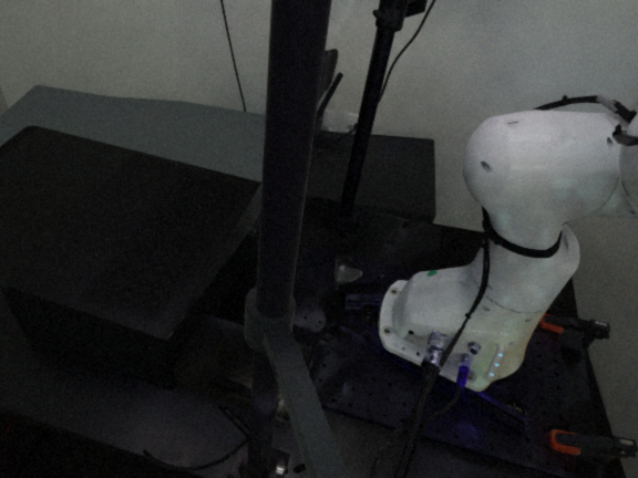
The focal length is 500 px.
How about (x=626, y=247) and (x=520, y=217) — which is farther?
(x=626, y=247)

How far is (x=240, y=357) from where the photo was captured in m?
0.709

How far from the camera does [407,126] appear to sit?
1892 mm

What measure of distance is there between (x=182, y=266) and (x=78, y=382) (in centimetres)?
22.9

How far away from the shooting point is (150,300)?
0.653m

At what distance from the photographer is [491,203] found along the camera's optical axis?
1.691 feet

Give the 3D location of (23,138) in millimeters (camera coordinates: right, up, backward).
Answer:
(-660, 224, -1089)

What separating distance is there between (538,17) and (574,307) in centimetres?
106.9

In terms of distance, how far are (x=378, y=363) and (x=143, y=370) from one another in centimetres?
34.9

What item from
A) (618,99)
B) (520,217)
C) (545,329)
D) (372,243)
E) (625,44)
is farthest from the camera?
(618,99)

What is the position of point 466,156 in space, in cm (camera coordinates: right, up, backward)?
(15.5, 8.7, -52.7)

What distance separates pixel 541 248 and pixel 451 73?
1330 mm

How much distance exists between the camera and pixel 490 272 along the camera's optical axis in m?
0.633

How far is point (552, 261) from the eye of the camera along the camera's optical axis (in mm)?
570

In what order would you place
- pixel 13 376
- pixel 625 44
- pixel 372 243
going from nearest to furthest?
1. pixel 13 376
2. pixel 372 243
3. pixel 625 44

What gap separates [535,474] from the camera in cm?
69.4

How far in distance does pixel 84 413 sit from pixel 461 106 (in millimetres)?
1582

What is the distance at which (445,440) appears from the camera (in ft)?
2.294

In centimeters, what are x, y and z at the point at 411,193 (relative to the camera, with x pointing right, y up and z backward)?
(30.6, 15.2, -165.9)

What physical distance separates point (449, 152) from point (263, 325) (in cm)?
170.9

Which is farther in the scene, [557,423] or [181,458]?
[557,423]

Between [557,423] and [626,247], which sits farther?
[626,247]

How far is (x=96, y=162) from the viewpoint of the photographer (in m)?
1.059
